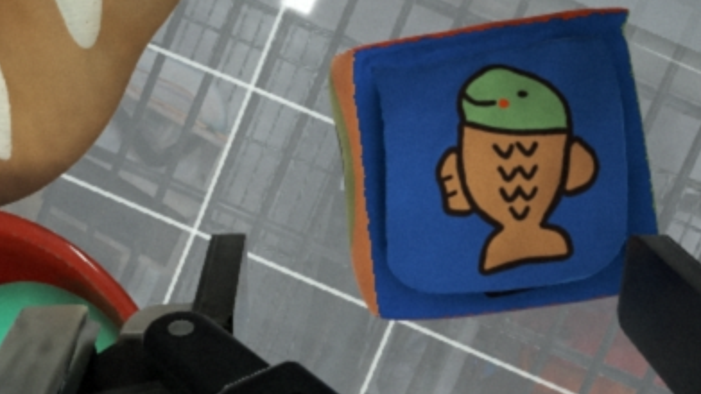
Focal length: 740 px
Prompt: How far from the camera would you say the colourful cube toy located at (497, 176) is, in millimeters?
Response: around 194 millimeters

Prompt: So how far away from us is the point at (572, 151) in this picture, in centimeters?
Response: around 19.6 centimeters

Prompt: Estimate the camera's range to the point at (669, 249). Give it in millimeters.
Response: around 154 millimeters

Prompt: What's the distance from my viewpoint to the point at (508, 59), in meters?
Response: around 0.200 meters

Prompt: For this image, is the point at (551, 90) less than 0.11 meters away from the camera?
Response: no

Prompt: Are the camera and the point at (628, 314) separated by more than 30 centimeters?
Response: no

